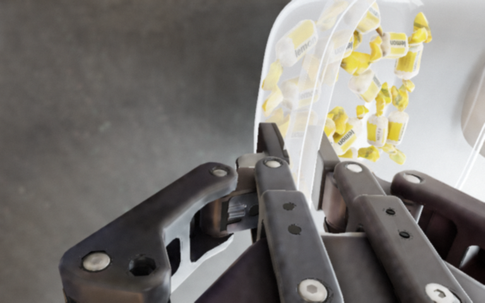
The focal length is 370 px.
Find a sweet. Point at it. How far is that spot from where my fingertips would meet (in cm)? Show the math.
Where the fingertips would meet: at (288, 143), depth ~ 16.9 cm
Sweet: at (400, 103), depth ~ 25.0 cm
Forward = object depth - fingertip depth = 25.0 - 16.9 = 8.1 cm
Right of the fingertips ~ 8.5 cm
Down from the fingertips ~ -2.9 cm
Distance = sqrt(forward**2 + right**2 + down**2) = sqrt(8.1**2 + 8.5**2 + (-2.9)**2) = 12.1 cm
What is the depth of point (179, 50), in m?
0.172
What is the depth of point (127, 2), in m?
0.149
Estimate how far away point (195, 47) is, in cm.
17.7
